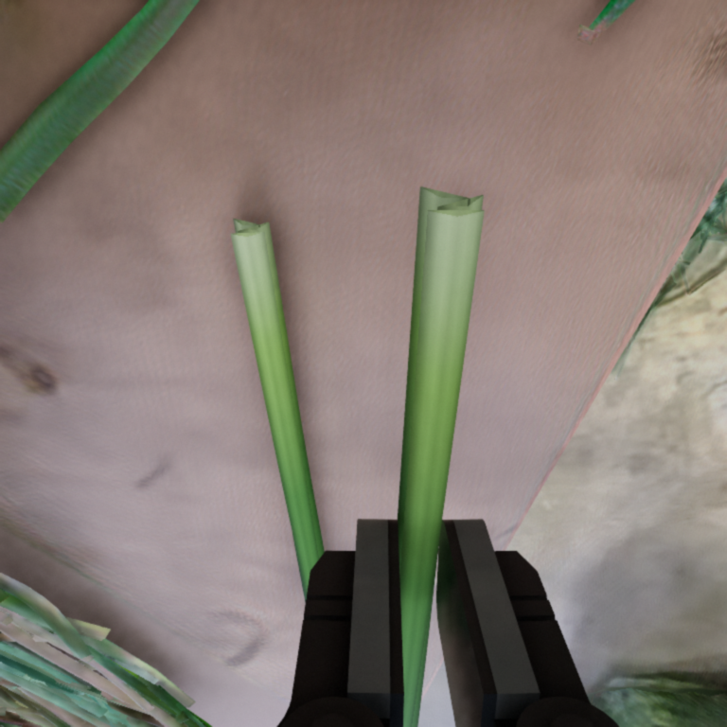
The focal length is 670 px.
How long would a straight line from the loose green leaf at (96,76) to the green stalk at (443,232) be? Answer: Close to 68 mm.
Estimate the camera's range to the loose green leaf at (96,76). Answer: The loose green leaf at (96,76) sits about 106 mm away.
how much deeper in the frame is pixel (9,721) than the green stalk at (443,232) Answer: Something like 164 mm.
What's the depth of pixel (374,567) in this frame? Answer: About 99 mm.
If I'm looking through this camera, how far away is pixel (361,619)? Answer: 89 mm.
How much greater is the camera distance to pixel (96,675) than to pixel (477,204)? Answer: Around 142 mm, I think.
What depth would a depth sensor at the camera report for pixel (540,668)? Answer: Maybe 86 mm.
At what distance from the camera does pixel (529,671) appear? Answer: Roughly 81 mm from the viewpoint.
